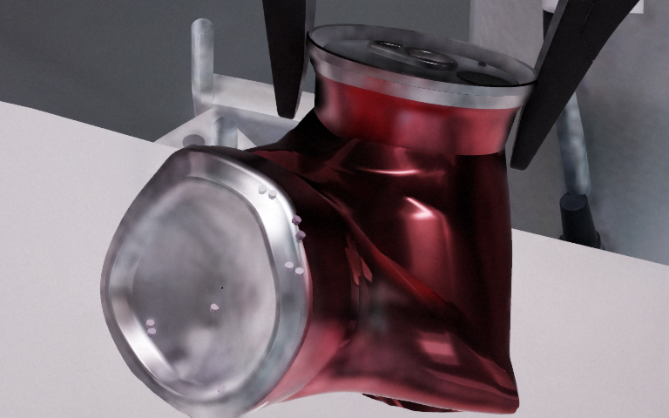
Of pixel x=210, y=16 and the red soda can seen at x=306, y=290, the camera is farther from pixel x=210, y=16.
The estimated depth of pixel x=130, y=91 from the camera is 1.99 m.
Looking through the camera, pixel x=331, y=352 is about 0.56 m away.
